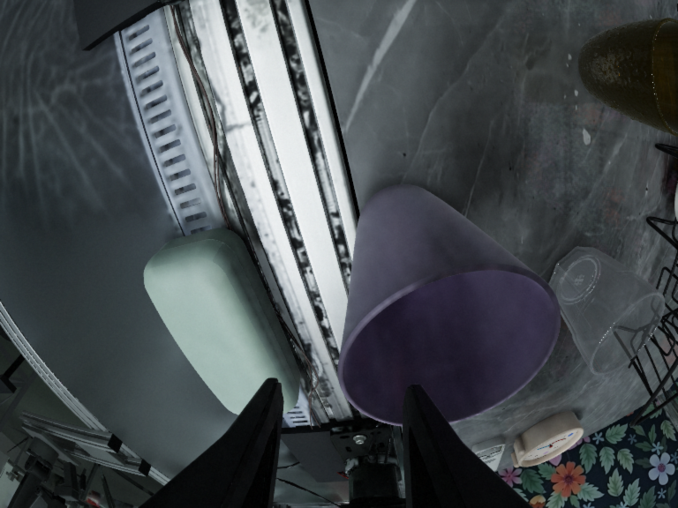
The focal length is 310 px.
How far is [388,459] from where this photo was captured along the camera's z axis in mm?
336

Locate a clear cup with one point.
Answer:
(610, 309)

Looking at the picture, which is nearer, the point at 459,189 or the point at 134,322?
the point at 459,189

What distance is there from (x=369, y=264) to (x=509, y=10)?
0.633 feet

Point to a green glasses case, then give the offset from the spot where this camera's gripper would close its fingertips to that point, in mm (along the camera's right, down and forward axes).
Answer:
(207, 282), offset (-80, -30, 76)

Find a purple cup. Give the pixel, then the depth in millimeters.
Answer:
(456, 303), 174 millimeters

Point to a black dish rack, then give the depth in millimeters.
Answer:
(648,388), 188 millimeters

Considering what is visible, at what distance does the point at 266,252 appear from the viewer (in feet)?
0.73

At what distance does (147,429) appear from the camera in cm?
37.3

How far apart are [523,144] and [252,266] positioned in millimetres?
212

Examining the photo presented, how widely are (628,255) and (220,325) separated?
0.38 m

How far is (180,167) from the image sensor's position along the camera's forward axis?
0.19 metres

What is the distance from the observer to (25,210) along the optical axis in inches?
7.74

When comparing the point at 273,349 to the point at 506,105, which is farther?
the point at 273,349

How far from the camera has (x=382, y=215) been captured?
0.500 ft

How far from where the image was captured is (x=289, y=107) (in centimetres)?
17.5

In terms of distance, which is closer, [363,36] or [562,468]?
[363,36]

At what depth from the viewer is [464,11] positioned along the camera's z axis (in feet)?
0.47

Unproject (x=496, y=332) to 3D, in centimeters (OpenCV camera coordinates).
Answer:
(7.8, 3.9, 13.9)

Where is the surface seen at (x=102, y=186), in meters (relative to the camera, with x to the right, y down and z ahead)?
(-0.184, -0.053, 0.192)

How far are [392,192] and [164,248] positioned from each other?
15.7 centimetres

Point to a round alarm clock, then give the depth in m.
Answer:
(559, 431), 0.336 m
